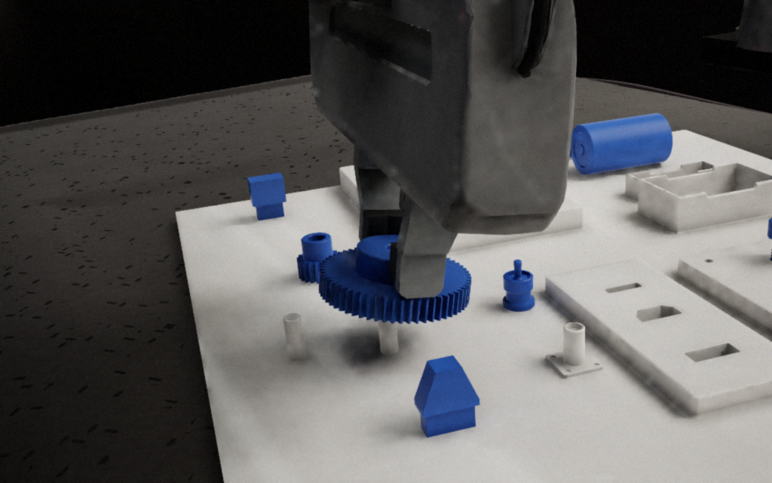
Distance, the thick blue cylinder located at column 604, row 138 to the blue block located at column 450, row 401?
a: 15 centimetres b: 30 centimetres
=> b
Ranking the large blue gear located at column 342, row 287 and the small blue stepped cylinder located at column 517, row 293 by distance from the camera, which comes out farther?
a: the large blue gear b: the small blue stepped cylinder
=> b
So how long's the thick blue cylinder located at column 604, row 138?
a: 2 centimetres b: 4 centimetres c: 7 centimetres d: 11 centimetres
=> c
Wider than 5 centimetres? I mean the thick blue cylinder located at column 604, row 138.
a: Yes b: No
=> b
